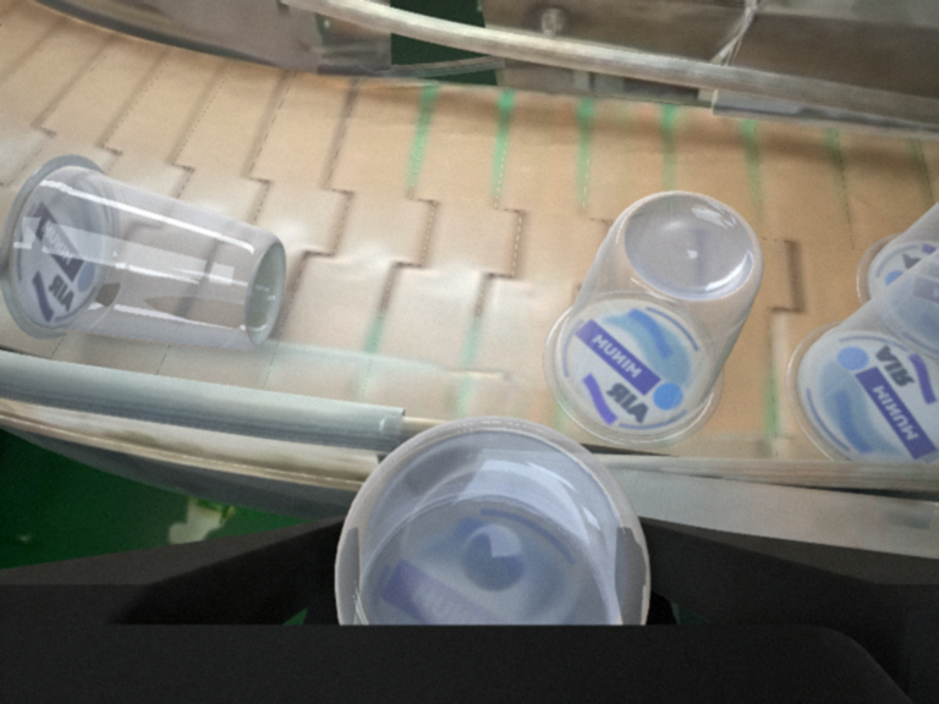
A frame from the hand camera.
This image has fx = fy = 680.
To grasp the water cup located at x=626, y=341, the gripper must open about 5.1 centimeters.
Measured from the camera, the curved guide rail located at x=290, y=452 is 22.7 centimeters away.
